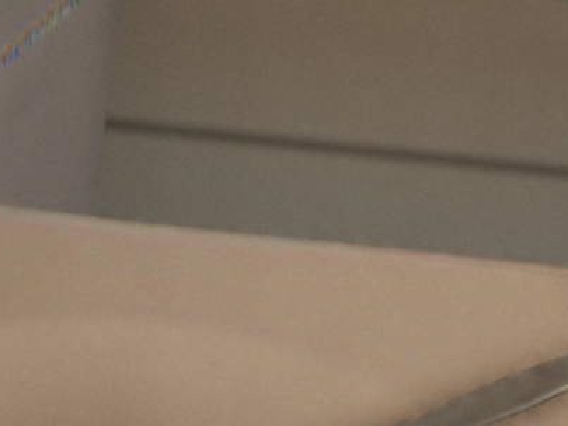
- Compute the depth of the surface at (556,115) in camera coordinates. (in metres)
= 0.862
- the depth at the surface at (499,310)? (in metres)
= 0.602
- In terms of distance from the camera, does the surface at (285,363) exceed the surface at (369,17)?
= No
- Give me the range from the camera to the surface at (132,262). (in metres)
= 0.615
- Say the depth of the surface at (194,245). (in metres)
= 0.614
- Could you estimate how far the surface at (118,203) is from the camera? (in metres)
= 0.873
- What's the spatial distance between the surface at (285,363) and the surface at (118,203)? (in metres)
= 0.276
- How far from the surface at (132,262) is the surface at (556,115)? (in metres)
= 0.278
